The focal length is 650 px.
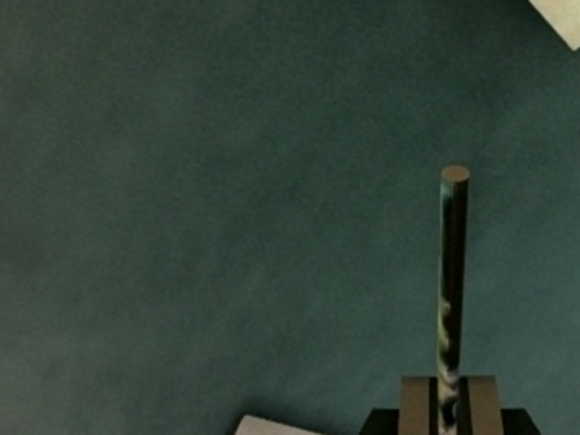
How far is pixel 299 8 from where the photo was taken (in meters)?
0.145

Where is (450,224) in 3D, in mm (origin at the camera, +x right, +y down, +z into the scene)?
(24, 1, 94)

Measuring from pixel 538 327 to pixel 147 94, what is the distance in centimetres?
13.1

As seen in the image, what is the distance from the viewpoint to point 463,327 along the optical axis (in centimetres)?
19.9

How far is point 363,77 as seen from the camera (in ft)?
0.502

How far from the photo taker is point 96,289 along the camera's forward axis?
0.211 meters

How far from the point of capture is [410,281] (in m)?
0.191

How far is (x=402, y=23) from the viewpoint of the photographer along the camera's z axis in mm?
143

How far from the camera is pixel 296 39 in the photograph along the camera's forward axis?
150 millimetres

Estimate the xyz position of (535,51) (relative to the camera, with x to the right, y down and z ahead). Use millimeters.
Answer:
(57, -39, 141)

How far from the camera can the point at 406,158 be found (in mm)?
165

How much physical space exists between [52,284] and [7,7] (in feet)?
0.283

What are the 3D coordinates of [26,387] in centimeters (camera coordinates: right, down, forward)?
(-8.3, 5.4, 24.5)

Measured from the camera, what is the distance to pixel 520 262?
0.592 ft
